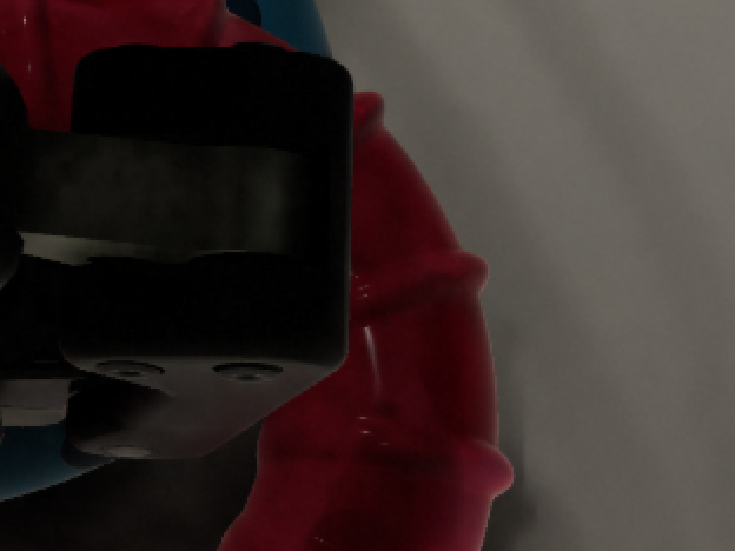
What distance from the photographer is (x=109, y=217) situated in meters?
0.452

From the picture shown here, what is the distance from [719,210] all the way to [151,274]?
166 millimetres

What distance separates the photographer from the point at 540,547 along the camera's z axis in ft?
1.914

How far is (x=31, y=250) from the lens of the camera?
1.504ft

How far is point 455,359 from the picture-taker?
0.554 m

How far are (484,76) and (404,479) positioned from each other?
0.282 feet

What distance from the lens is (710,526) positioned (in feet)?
1.916

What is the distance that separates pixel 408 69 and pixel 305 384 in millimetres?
162

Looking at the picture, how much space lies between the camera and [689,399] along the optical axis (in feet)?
1.950

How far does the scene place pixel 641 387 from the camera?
595 millimetres

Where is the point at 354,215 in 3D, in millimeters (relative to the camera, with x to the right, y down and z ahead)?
(-1, -6, 553)

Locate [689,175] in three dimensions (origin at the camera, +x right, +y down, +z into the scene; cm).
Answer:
(3.7, -1.1, 61.3)

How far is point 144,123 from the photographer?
17.98 inches

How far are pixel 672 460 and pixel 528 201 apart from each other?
0.039 metres

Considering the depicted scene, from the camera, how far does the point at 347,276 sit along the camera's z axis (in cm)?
45.8

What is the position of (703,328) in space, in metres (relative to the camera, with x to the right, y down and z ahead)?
(0.037, 0.006, 0.600)
